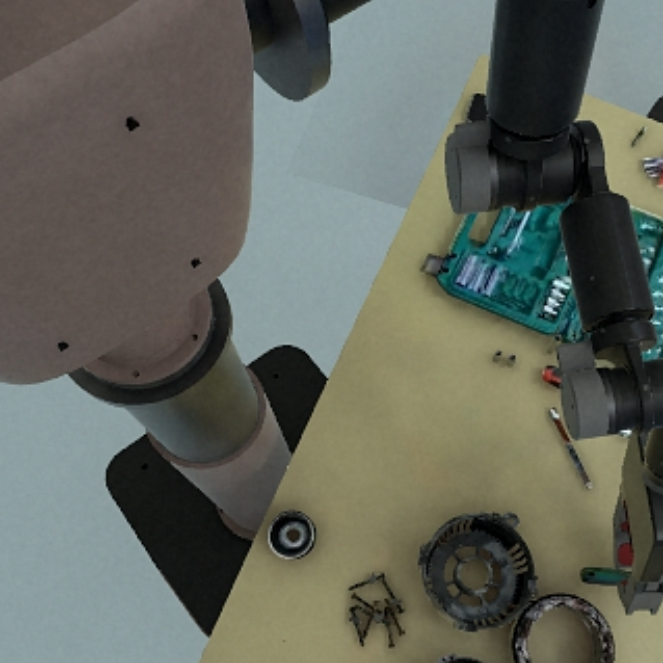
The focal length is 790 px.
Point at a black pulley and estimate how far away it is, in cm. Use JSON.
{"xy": [306, 543], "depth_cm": 103.3}
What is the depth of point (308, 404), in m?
1.66
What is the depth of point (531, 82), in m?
0.62
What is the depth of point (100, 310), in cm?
51.9
